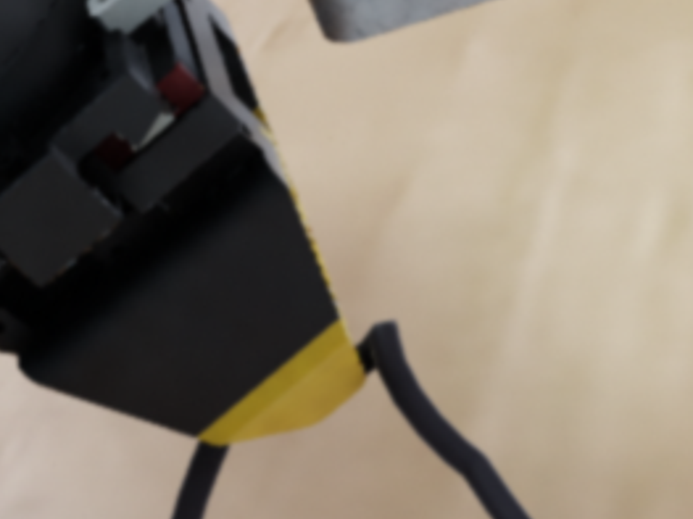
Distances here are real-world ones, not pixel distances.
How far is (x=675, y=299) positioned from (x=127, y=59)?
1.292 feet

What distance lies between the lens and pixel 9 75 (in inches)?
16.74

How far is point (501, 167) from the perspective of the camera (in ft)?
2.821

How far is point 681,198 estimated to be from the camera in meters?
0.836

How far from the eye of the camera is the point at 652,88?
35.85 inches

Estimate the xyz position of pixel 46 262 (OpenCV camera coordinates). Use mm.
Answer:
(-51, 0, 416)

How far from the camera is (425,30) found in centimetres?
96.0

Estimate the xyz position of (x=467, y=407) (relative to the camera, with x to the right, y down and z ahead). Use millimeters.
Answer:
(36, 44, 730)

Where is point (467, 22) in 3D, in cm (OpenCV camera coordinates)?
(4.8, -9.4, 96.5)

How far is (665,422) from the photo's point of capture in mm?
719

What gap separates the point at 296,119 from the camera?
2.939 ft

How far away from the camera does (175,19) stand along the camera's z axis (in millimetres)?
442

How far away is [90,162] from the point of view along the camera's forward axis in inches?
16.39
